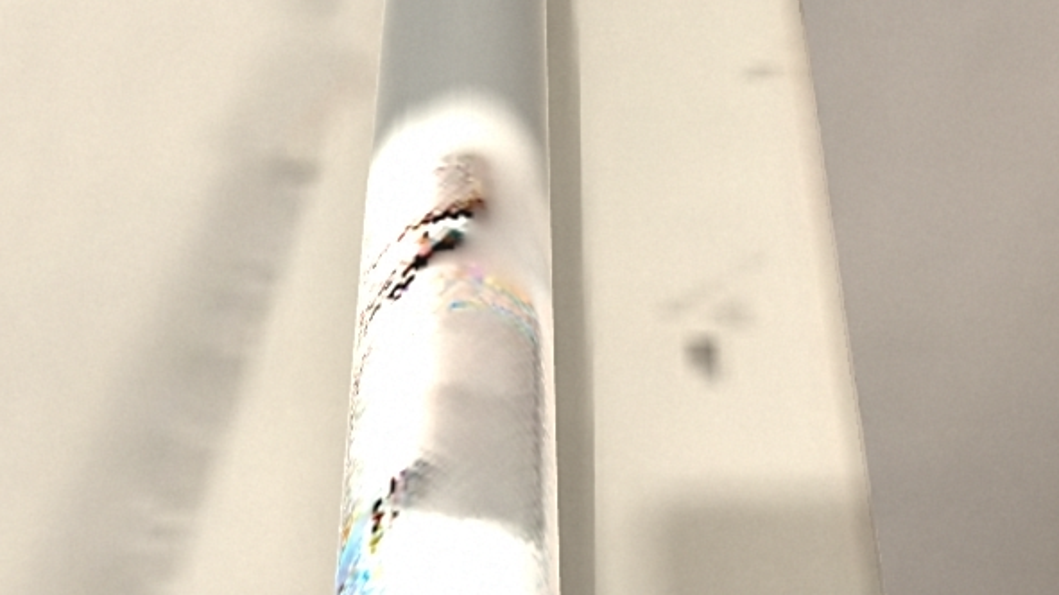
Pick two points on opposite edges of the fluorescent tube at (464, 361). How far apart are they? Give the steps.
Physical size ≈ 2.4 cm
Endpoints: (353, 361), (553, 361)
Size in the image = 553 - 353 = 200 px
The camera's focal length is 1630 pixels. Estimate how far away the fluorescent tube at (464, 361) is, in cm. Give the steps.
Depth = focal length * physical size / size in the image = 1630 * 2.4 / 200 = 19.6 cm
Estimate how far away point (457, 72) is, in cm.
21.9
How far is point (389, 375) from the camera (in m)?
0.19
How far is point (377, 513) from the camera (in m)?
0.17
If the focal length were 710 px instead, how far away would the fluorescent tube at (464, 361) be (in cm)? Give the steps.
Depth = focal length * physical size / size in the image = 710 * 2.4 / 200 = 8.5 cm
